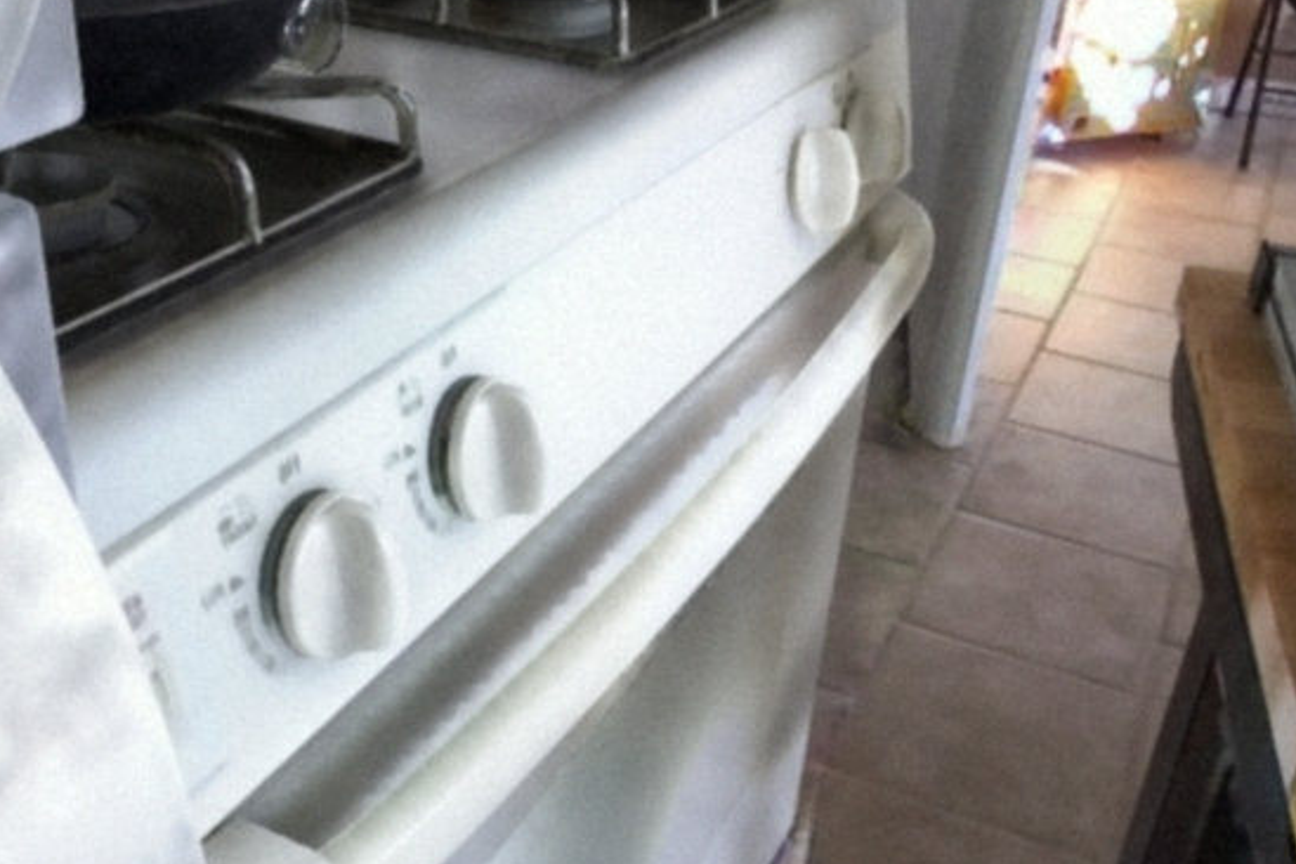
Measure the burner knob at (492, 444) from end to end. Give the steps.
Real span ≈ 5.1 cm
Edge pixels: (492, 375), (492, 521)
Span in the image = 521 - 375 = 146 px
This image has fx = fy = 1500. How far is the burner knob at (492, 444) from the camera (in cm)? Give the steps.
Depth = focal length · real span / span in the image = 1500 · 5.1 / 146 = 52.4 cm
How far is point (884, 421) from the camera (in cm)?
235.9
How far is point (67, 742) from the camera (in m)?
0.20
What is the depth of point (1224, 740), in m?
0.82
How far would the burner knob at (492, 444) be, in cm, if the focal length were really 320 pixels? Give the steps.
Depth = focal length · real span / span in the image = 320 · 5.1 / 146 = 11.2 cm
